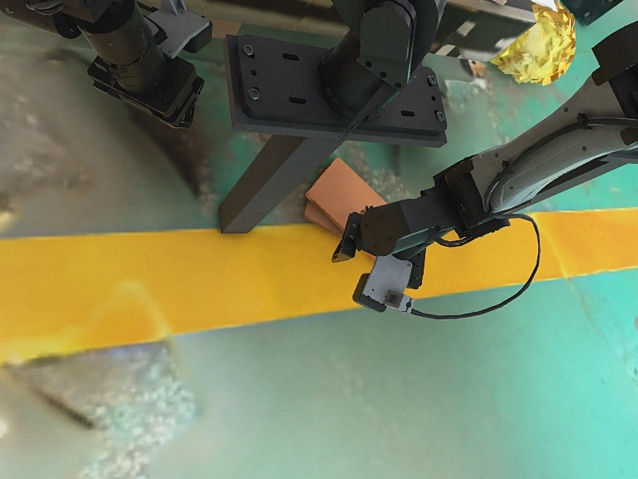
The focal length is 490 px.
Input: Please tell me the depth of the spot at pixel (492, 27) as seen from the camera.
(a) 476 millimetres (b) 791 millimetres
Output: b
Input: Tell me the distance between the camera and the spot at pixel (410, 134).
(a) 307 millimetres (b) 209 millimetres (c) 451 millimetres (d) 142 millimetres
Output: c
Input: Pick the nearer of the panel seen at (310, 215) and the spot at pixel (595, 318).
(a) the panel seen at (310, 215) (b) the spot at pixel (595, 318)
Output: a
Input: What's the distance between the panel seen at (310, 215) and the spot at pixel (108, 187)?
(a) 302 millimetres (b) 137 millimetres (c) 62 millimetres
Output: a
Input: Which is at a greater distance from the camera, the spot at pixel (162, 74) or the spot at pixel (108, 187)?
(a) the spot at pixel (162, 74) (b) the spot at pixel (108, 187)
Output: b
